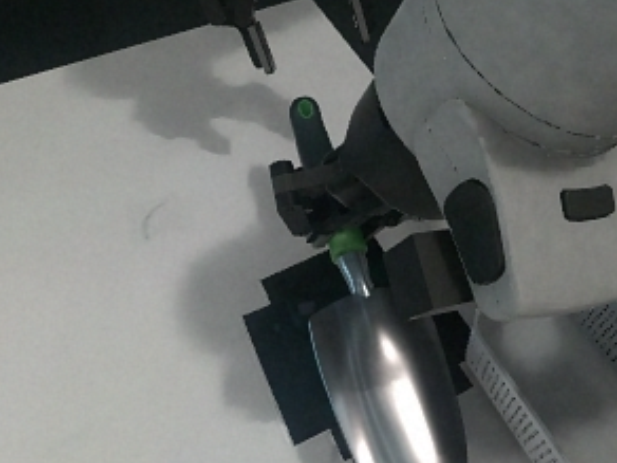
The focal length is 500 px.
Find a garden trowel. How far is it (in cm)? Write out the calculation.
Position in the image: (408, 400)
Edge pixels: (331, 406), (448, 367)
Apparent size = √((448 - 331)² + (406 - 367)²) = 123 px
Actual size ≈ 7.2 cm
Depth = focal length × actual size / apparent size = 500 × 7.2 / 123 = 29.3 cm
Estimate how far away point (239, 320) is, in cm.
39.0
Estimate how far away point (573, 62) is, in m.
0.12
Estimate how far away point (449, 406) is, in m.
0.28
